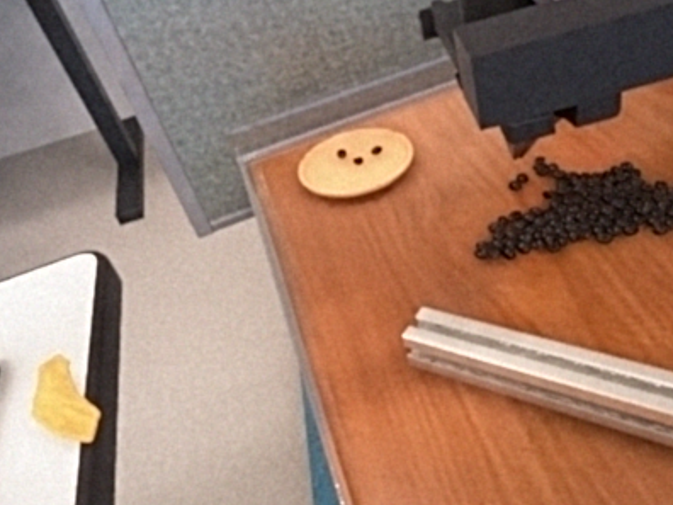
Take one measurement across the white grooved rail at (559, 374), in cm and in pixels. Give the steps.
Actual size ≈ 2.9 cm
Opposite edges: (550, 409), (568, 345)
Size in pixels = sqrt((568 - 550)^2 + (409 - 345)^2) = 66 px
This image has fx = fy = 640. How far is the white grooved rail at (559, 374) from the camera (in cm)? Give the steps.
Depth = focal length * actual size / size in pixels = 640 * 2.9 / 66 = 28.1 cm
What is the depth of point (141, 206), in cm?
185.0
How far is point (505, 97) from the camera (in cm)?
20.4
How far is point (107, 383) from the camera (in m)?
0.35
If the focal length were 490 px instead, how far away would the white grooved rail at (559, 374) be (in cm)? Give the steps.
Depth = focal length * actual size / size in pixels = 490 * 2.9 / 66 = 21.5 cm
